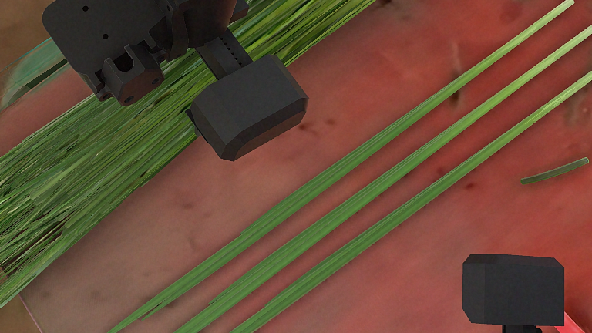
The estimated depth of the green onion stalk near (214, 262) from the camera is 0.633 meters.
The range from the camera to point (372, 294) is 0.624 meters.
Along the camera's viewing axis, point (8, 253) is 0.621 meters out.
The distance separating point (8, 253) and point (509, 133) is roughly 0.365 meters.
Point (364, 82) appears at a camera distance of 0.646 meters.
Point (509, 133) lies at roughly 0.627 meters from the camera.
